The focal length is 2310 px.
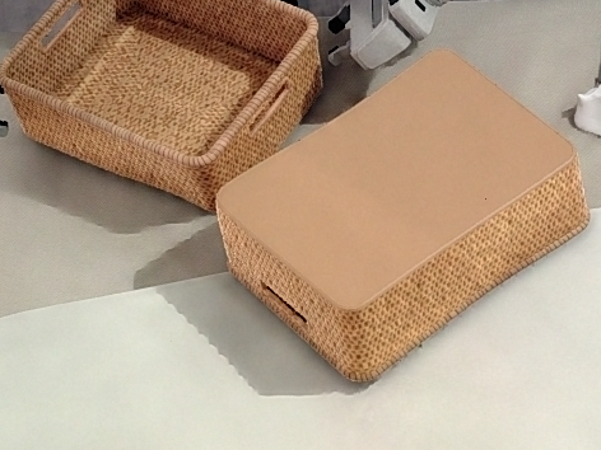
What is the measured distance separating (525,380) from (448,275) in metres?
0.159

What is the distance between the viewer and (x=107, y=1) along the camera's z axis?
326.9 cm

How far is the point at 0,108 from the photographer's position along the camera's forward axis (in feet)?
10.747

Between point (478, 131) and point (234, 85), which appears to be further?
point (234, 85)

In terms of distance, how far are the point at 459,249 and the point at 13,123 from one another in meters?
0.751

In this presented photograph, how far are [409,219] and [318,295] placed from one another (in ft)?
0.500

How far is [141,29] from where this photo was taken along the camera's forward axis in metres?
3.282

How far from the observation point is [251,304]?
2946mm

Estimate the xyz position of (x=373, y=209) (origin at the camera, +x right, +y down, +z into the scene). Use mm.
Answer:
(90, -20, 2845)

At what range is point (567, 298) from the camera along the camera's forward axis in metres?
2.885

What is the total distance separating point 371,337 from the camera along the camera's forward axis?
2.787 metres

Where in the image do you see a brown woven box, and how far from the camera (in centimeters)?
(377, 253), 279.7 centimeters

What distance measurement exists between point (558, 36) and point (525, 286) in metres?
0.444

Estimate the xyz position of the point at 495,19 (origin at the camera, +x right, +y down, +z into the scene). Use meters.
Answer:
(0.272, -0.286, 3.226)

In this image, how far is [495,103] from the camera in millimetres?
2936

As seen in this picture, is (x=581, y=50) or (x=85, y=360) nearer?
(x=85, y=360)

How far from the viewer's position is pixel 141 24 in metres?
3.288

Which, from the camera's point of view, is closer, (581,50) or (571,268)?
(571,268)

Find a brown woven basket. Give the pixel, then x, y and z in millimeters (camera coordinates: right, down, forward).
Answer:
(129,59), at (-241, -234, 3250)
